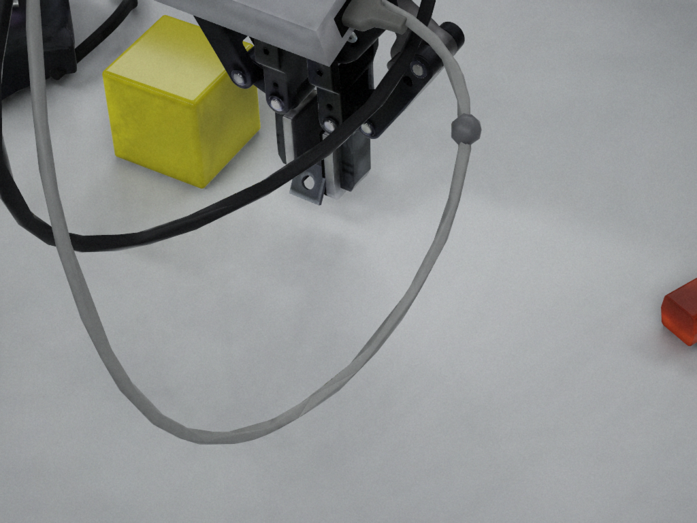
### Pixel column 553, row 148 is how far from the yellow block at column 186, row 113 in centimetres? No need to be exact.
17

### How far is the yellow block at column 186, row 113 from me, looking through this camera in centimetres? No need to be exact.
80

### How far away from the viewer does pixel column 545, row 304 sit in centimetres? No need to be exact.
78

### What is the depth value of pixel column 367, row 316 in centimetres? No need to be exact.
77

